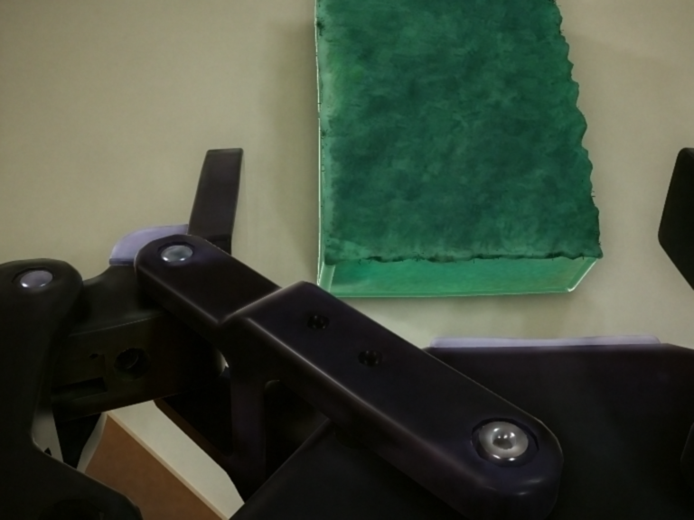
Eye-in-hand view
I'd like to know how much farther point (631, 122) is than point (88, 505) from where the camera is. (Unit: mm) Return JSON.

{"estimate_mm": 135}

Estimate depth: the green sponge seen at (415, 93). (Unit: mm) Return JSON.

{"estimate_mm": 188}

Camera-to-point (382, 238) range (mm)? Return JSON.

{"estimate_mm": 173}

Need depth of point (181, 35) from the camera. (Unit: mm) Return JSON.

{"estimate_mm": 216}

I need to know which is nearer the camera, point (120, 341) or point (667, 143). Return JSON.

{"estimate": "point (120, 341)"}

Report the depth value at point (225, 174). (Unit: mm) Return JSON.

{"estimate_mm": 143}

